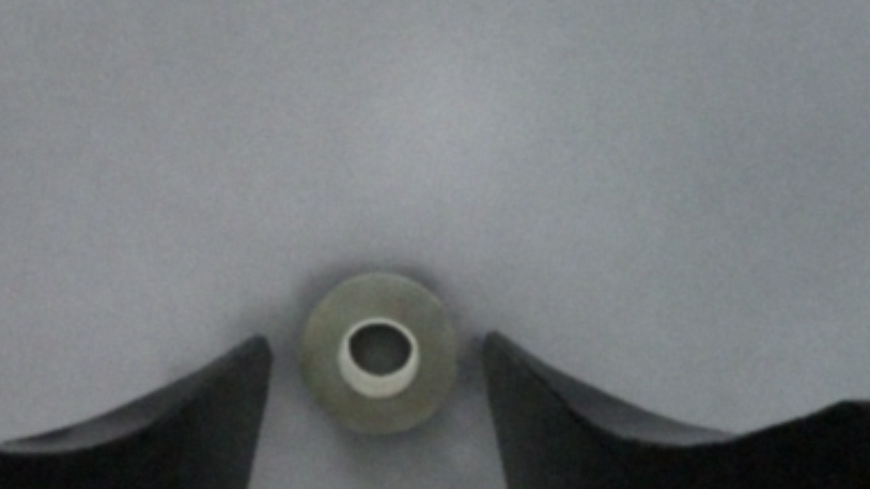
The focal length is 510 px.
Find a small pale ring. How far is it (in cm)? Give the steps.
Position in the image: (421, 379)
Endpoints: (323, 410), (436, 298)
Apparent span = √((436 - 323)² + (410 - 298)²) = 159 px
Real span ≈ 4.7 cm
Depth = focal length × real span / apparent span = 510 × 4.7 / 159 = 15.1 cm
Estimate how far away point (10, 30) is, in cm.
15.7
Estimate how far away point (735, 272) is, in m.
0.165
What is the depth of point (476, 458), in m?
0.174
